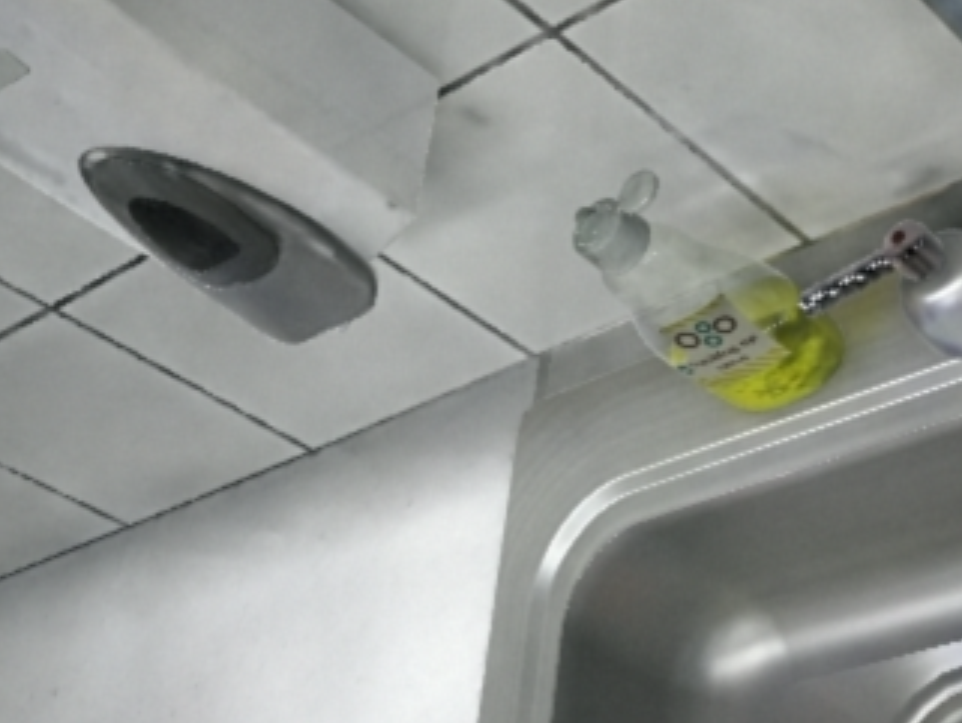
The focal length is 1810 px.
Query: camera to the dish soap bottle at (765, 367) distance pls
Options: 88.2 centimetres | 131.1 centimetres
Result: 88.2 centimetres
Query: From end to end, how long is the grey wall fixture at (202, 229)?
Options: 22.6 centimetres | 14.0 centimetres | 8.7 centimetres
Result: 14.0 centimetres
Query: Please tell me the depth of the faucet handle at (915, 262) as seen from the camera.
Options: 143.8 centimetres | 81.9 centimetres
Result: 81.9 centimetres
